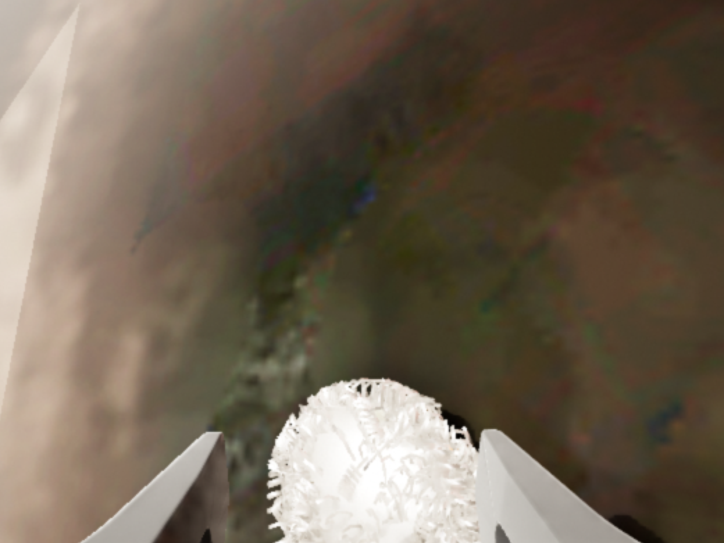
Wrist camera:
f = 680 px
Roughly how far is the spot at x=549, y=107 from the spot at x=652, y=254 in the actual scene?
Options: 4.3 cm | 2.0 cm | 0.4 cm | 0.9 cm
4.3 cm
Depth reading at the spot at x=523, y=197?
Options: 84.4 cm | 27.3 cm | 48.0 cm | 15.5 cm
15.5 cm
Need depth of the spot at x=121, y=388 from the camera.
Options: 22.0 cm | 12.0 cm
22.0 cm
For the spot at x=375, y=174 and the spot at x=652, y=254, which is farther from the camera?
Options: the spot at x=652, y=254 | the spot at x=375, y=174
the spot at x=375, y=174
